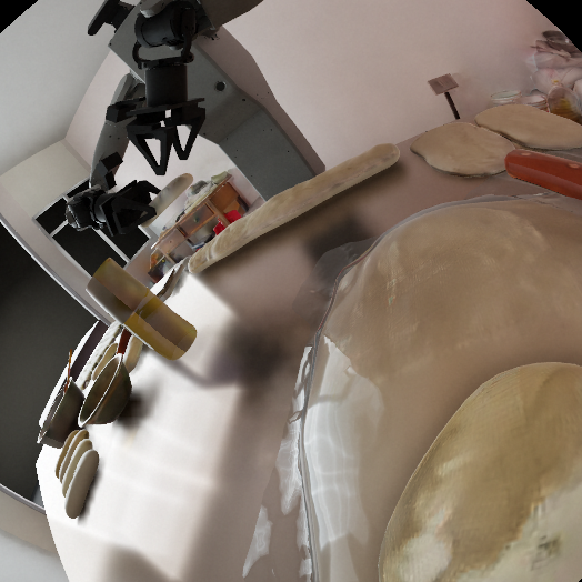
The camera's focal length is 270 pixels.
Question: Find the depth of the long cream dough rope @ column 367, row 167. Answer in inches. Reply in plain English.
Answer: The long cream dough rope @ column 367, row 167 sits 15.6 in from the camera.

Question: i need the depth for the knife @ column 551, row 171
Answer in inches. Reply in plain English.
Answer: The knife @ column 551, row 171 sits 3.8 in from the camera.

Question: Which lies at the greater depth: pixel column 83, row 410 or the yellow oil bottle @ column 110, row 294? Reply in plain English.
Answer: Of pixel column 83, row 410 and the yellow oil bottle @ column 110, row 294, the camera is farther from pixel column 83, row 410.

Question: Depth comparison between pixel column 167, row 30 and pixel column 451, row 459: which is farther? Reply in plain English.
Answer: As for pixel column 167, row 30 and pixel column 451, row 459, the farther away is pixel column 167, row 30.

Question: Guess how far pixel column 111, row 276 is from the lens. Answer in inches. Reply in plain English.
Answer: From the lens, pixel column 111, row 276 is about 11.9 in away.

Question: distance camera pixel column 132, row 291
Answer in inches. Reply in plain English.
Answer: In camera coordinates, pixel column 132, row 291 has a depth of 12.6 in.

